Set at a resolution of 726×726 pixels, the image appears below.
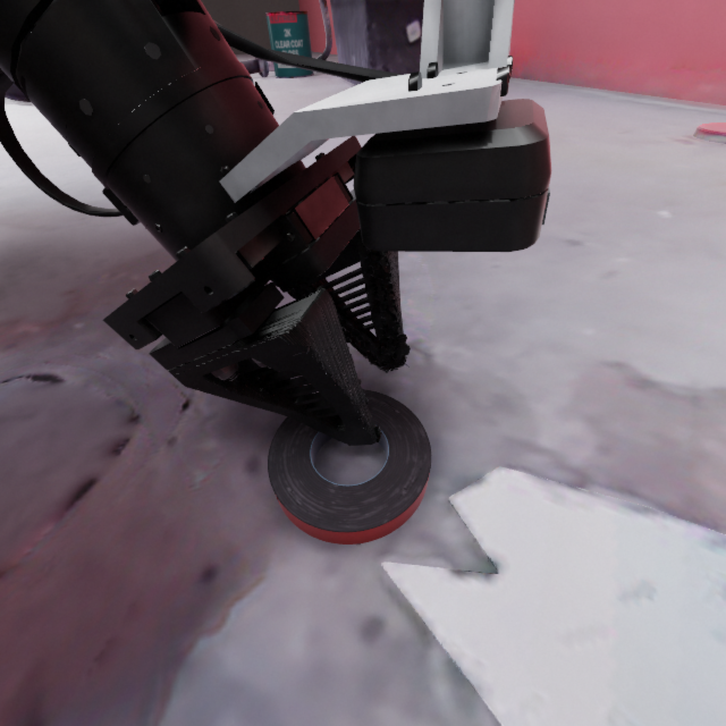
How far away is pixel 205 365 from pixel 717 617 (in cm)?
18.9

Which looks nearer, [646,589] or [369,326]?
[646,589]

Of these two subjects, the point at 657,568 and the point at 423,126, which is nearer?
the point at 423,126

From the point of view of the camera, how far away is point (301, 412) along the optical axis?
145mm

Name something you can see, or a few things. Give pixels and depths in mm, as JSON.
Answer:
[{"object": "tape roll", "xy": [396, 500], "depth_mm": 142}]

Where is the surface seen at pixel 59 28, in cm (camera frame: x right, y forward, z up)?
(-6.9, 8.2, 7.7)

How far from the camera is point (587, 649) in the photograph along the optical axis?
11.5 cm

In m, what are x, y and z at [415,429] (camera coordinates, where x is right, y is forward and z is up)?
(0.025, 0.167, -0.031)

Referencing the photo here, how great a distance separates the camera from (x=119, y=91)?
88 millimetres

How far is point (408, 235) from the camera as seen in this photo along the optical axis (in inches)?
3.22

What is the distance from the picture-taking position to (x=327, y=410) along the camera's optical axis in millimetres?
145

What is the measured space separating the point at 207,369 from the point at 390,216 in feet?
0.25

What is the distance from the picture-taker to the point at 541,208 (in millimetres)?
73

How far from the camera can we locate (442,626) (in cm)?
12.1

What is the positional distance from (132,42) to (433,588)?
0.18m

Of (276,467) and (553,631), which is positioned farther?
(276,467)

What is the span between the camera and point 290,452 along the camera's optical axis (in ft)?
0.53

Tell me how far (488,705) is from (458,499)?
6.3cm
